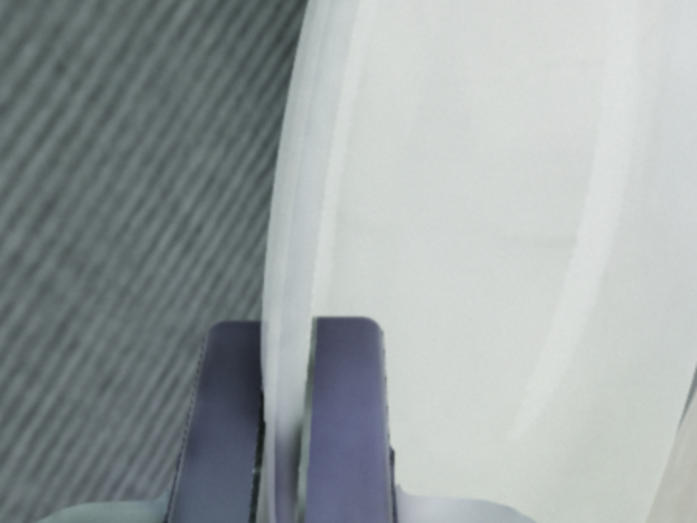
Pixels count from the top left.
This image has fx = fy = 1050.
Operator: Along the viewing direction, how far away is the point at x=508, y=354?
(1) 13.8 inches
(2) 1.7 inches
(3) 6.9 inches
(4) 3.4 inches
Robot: (3) 6.9 inches
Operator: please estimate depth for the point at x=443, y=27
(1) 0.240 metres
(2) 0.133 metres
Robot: (2) 0.133 metres
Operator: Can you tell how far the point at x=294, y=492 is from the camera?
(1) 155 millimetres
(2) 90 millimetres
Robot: (2) 90 millimetres
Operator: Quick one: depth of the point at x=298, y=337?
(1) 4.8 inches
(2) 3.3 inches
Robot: (2) 3.3 inches
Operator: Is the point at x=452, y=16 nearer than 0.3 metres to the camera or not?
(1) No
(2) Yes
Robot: (2) Yes
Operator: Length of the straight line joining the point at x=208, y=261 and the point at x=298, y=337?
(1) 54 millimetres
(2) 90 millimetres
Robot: (1) 54 millimetres
